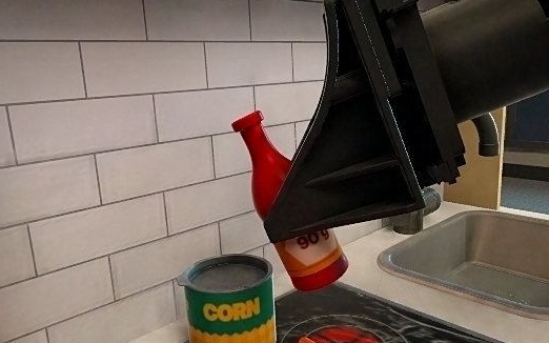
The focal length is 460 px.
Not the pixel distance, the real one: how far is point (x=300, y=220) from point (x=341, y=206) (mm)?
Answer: about 22 mm
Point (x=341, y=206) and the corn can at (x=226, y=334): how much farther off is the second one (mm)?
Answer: about 64 mm
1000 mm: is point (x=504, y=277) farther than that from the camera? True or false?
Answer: false
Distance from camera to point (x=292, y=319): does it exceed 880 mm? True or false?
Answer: false
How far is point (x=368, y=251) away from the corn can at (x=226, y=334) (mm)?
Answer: about 237 mm
